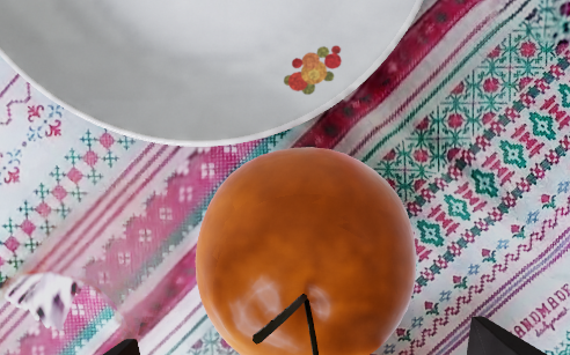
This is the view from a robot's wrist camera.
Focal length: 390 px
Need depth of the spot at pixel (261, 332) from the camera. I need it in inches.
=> Estimated at 3.0 in.
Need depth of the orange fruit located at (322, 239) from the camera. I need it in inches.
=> Estimated at 4.2 in.
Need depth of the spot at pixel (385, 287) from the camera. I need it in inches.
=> Estimated at 4.4 in.
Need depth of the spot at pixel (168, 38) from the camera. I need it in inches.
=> Estimated at 6.6 in.
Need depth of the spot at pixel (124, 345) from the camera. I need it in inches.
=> Estimated at 4.1 in.
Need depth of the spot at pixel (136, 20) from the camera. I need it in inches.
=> Estimated at 6.6 in.
